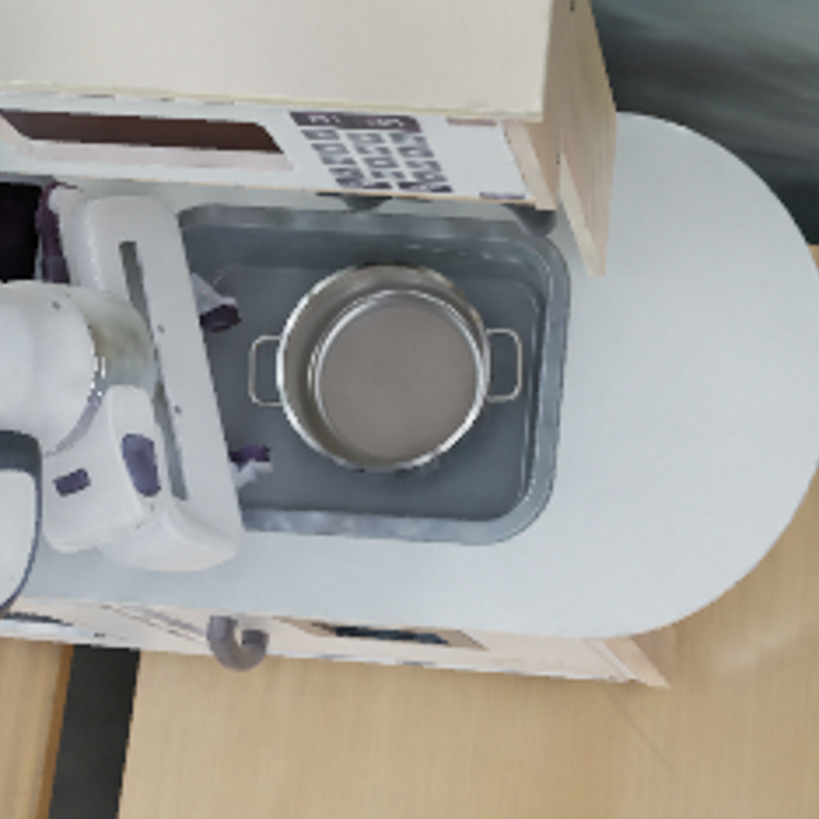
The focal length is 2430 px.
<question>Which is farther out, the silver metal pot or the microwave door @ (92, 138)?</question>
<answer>silver metal pot</answer>
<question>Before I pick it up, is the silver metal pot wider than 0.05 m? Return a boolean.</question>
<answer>true</answer>
